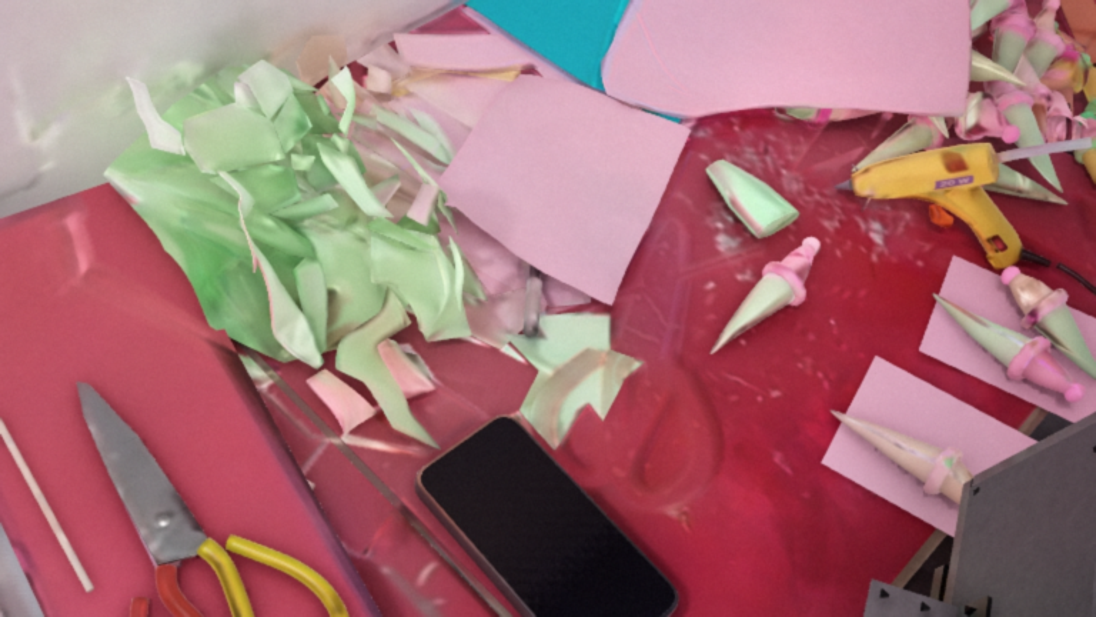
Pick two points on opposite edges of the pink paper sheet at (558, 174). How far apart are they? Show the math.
True size ≈ 15.0 cm
Endpoints: (471, 134), (651, 218)
Size in the image = √((651 − 471)² + (218 − 134)²) = 199 px
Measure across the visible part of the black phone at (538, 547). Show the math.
True size ≈ 8.1 cm
Endpoints: (497, 588), (591, 498)
Size in the image = √((591 − 497)² + (588 − 498)²) = 130 px
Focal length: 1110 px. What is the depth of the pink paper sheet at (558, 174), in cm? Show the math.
Distance = focal length × true size ÷ size in the image = 1110 × 15.0 ÷ 199 = 83.7 cm
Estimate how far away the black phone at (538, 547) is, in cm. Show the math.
Distance = focal length × true size ÷ size in the image = 1110 × 8.1 ÷ 130 = 69.2 cm
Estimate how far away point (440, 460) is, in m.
0.69
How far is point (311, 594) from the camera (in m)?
0.62
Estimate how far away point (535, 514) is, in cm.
67.6
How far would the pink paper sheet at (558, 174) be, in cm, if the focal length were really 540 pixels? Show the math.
Distance = focal length × true size ÷ size in the image = 540 × 15.0 ÷ 199 = 40.7 cm
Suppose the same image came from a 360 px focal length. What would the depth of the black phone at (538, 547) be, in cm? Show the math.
Distance = focal length × true size ÷ size in the image = 360 × 8.1 ÷ 130 = 22.4 cm
